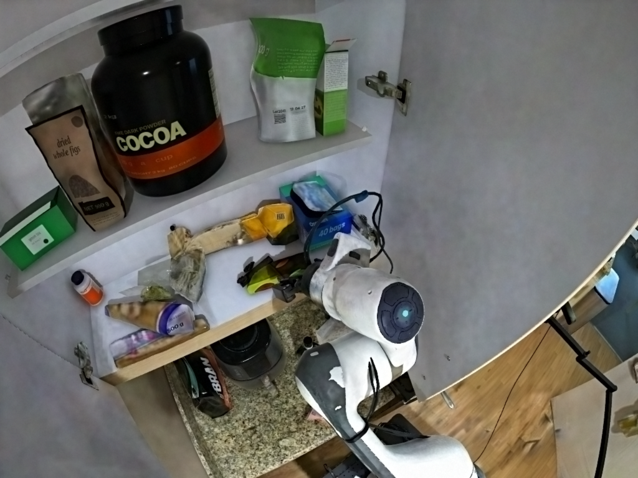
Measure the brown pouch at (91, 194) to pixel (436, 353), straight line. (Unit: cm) ~63.2 cm
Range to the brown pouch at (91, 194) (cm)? ~33.9 cm
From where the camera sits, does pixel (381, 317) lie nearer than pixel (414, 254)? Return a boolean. true
